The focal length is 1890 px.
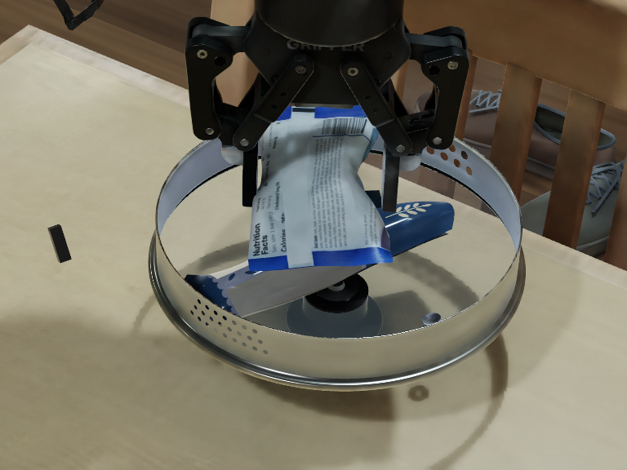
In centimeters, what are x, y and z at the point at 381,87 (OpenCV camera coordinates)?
(3.5, -7.6, 97.3)

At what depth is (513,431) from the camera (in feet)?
3.319

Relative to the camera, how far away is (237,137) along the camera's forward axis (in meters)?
0.970

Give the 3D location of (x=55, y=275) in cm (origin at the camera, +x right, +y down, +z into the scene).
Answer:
(-15.0, 2.4, 110.0)

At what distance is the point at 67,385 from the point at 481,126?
1.482 metres

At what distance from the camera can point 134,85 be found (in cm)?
124.9

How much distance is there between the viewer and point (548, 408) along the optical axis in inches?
40.39

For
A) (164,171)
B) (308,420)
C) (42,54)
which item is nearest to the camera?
(308,420)

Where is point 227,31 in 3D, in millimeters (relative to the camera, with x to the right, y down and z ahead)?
(-43, -102, 945)

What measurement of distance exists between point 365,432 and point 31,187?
11.32 inches

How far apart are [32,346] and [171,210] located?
0.355 ft

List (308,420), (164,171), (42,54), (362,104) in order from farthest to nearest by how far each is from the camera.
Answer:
(42,54), (164,171), (308,420), (362,104)

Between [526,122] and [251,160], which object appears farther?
[526,122]

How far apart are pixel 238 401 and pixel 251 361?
0.204 ft

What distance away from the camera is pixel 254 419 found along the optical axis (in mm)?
1014

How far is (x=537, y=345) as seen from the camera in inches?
41.90

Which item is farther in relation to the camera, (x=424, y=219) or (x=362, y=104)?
(x=424, y=219)

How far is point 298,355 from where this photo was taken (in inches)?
37.50

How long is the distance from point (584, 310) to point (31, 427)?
1.059 ft

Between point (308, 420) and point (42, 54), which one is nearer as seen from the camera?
point (308, 420)

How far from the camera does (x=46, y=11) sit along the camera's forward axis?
2714mm

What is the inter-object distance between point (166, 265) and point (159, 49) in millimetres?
1687

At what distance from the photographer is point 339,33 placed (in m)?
0.901
